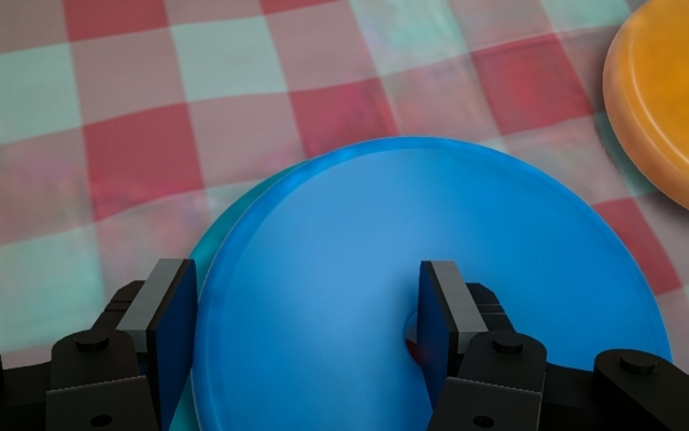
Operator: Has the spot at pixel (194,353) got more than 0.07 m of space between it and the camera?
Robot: yes
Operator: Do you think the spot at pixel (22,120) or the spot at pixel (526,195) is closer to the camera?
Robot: Measured from the camera, the closer of the spot at pixel (22,120) and the spot at pixel (526,195) is the spot at pixel (526,195).
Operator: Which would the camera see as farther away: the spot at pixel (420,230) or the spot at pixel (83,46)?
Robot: Of the spot at pixel (420,230) and the spot at pixel (83,46), the one farther from the camera is the spot at pixel (83,46).
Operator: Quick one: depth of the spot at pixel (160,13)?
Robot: By my estimate, the spot at pixel (160,13) is 0.232 m from the camera.
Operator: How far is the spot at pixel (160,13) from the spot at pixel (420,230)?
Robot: distance from the spot at pixel (160,13) to the spot at pixel (420,230) is roughly 0.118 m
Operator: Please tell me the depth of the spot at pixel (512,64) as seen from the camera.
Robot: The estimated depth of the spot at pixel (512,64) from the camera is 0.235 m.
